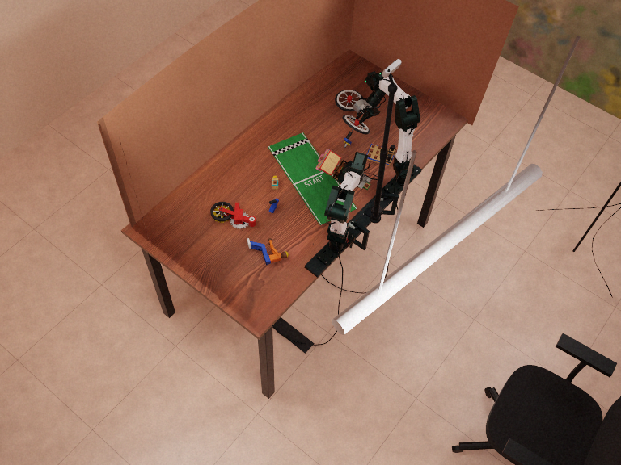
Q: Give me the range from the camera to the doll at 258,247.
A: 9.9ft
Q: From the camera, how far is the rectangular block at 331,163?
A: 10.0ft
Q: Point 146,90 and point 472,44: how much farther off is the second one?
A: 1.8ft
